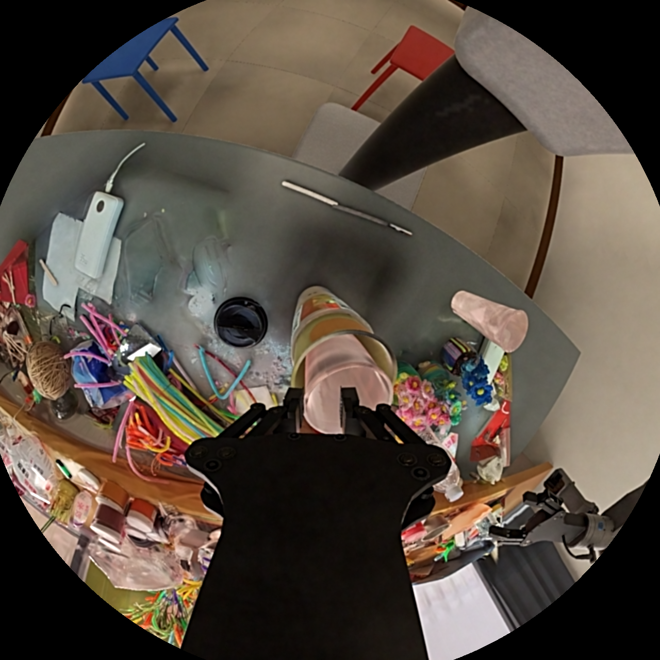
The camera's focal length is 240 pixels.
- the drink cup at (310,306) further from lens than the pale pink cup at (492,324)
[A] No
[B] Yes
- A
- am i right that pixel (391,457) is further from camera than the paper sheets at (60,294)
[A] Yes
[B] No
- B
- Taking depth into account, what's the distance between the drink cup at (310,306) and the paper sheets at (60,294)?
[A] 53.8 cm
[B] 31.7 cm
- A
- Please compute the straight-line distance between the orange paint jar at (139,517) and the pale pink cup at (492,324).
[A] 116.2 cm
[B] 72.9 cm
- B
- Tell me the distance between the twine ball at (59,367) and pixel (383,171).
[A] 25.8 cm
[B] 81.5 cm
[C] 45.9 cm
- B
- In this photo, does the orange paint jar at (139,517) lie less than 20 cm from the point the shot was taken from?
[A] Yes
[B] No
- B
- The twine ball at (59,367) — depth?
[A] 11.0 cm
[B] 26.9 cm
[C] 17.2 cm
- B
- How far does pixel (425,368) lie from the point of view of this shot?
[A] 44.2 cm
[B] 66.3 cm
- A
